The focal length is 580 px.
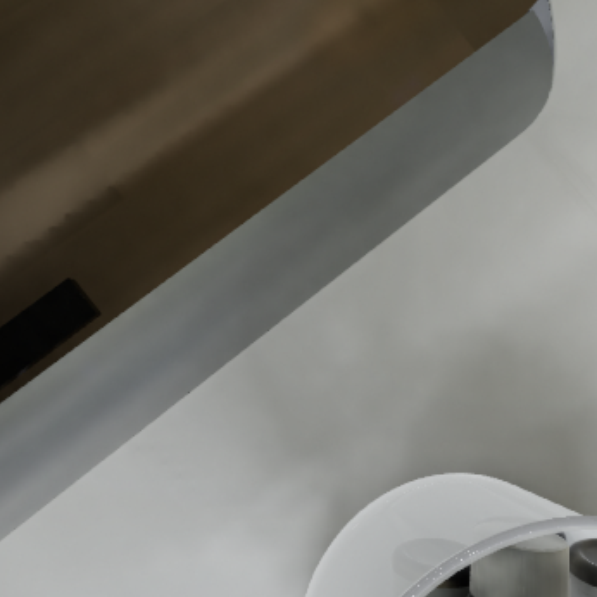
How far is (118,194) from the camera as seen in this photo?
89.3 cm

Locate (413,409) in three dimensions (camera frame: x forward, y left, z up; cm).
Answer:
(19.1, -3.8, -3.6)

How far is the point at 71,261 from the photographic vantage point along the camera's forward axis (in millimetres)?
885

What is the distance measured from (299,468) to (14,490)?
8.6 cm

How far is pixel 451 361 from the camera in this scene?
0.630ft

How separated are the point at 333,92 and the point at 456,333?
2.663 feet

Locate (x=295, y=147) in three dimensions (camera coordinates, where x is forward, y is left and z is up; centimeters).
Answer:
(91.8, 0.3, 24.4)

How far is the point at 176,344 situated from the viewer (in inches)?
7.41

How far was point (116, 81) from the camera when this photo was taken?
35.33 inches

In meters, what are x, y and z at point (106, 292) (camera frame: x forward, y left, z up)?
(0.888, 0.288, 0.012)

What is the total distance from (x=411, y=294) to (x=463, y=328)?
2.1cm

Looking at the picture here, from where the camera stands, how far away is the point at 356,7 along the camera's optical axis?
0.933 metres

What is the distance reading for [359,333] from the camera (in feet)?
0.623

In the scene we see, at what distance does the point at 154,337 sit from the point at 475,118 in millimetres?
132

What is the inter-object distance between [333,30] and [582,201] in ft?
2.750

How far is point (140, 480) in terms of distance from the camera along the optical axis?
183 millimetres

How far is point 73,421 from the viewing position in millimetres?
185

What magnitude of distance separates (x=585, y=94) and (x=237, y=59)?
2.642ft
